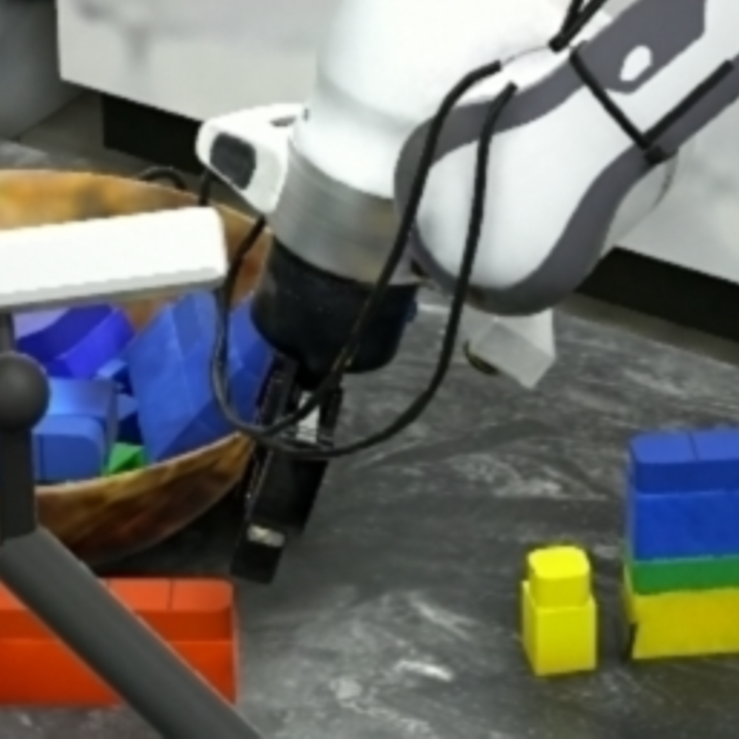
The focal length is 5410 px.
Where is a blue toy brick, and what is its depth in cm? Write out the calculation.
Position in the image: (694, 493)
Opposite edges: (686, 431), (694, 557)
Apparent size = √((694 − 686)² + (557 − 431)²) = 126 px
Physical size ≈ 6.3 cm
Distance from the camera = focal length × physical size ÷ apparent size = 5410 × 6.3 ÷ 126 = 270.5 cm
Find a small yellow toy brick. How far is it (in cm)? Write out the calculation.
Position in the image: (547, 645)
Opposite edges: (559, 547), (559, 672)
Apparent size = 672 − 547 = 125 px
Physical size ≈ 6.3 cm
Distance from the camera = focal length × physical size ÷ apparent size = 5410 × 6.3 ÷ 125 = 272.7 cm
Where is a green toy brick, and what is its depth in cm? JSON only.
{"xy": [642, 570], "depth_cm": 269.6}
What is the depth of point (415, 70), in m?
2.482
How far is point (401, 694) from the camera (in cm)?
270.0
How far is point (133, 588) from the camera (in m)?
2.690
